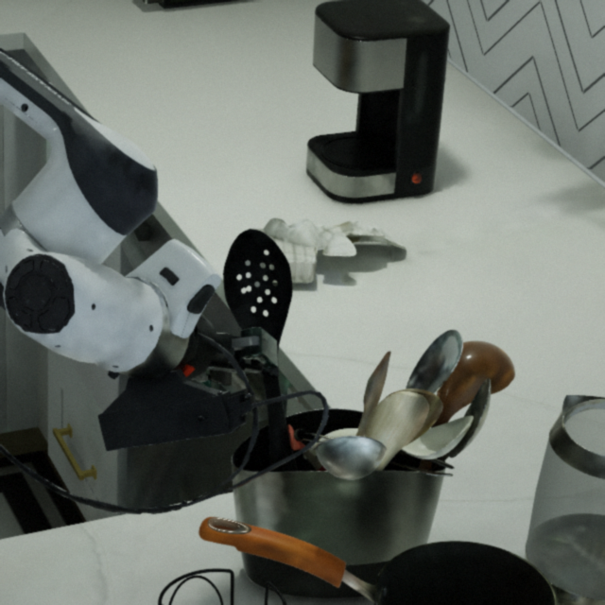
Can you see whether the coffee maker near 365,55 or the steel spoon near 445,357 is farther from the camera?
The coffee maker.
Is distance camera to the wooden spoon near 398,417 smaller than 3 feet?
Nope.
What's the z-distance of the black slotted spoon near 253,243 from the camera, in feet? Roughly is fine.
7 feet.
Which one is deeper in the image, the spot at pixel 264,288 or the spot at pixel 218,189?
The spot at pixel 218,189.
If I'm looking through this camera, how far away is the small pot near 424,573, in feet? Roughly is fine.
6 feet.
